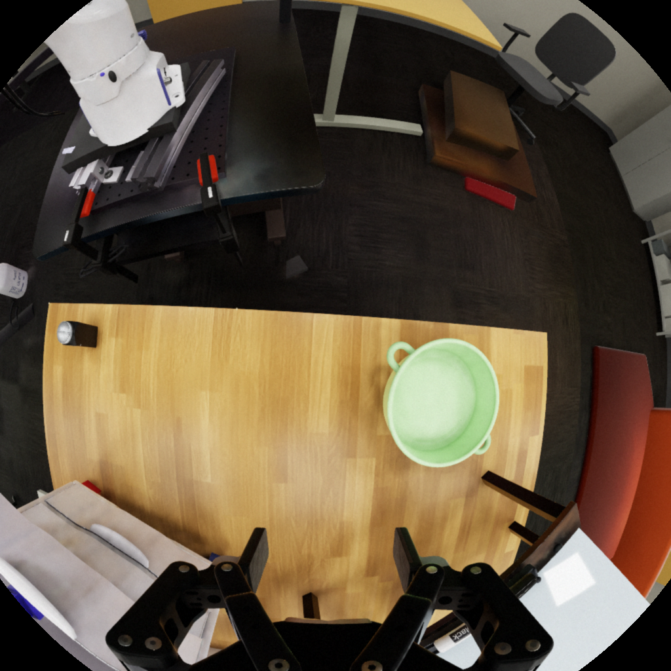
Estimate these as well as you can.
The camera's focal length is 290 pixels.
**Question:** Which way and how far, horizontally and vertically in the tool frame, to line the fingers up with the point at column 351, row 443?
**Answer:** right by 2.4 centimetres, down by 1.3 centimetres

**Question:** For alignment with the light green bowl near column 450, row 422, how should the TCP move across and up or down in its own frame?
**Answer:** right by 16.2 centimetres, up by 1.2 centimetres

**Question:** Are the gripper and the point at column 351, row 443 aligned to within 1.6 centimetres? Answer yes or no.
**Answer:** no

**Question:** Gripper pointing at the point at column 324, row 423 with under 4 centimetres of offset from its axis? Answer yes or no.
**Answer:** yes

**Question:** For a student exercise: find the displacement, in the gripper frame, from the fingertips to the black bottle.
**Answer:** left by 35.1 centimetres, up by 12.7 centimetres, forward by 12.6 centimetres

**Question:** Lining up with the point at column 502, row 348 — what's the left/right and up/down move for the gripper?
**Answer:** right by 27.8 centimetres, up by 11.5 centimetres

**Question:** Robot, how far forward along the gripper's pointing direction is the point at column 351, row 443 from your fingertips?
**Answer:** 23.1 centimetres

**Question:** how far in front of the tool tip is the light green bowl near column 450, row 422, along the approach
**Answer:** 22.2 centimetres

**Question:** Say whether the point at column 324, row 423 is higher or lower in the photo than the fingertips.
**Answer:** higher

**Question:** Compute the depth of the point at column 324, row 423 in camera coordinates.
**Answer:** 36.5 centimetres

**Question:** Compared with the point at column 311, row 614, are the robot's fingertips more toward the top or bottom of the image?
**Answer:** top

